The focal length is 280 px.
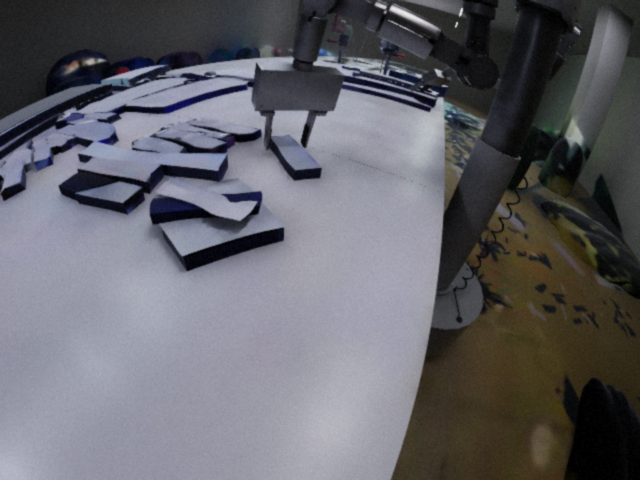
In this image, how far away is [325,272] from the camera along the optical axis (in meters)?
0.351

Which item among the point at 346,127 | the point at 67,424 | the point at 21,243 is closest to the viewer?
the point at 67,424

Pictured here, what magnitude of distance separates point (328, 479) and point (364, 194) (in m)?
0.449

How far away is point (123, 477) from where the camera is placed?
13.2cm

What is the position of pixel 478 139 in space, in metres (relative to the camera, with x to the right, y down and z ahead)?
(0.483, -0.306, 0.730)

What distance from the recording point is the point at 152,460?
15.3 cm

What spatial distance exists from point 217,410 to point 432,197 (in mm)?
534

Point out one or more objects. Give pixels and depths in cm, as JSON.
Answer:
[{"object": "elongated block", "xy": [297, 157], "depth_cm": 54.4}]

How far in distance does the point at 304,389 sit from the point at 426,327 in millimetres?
161

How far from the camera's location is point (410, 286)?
0.353 meters

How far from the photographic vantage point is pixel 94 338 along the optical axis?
22.0 centimetres

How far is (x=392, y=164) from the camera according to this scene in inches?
25.60

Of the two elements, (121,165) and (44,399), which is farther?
(121,165)

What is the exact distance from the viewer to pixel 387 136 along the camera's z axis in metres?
0.821

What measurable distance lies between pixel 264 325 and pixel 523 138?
0.835 metres

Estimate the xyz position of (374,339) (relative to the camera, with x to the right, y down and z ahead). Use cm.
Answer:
(5.8, 10.7, 28.6)

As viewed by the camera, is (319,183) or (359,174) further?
(359,174)

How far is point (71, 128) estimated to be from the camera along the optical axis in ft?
1.906
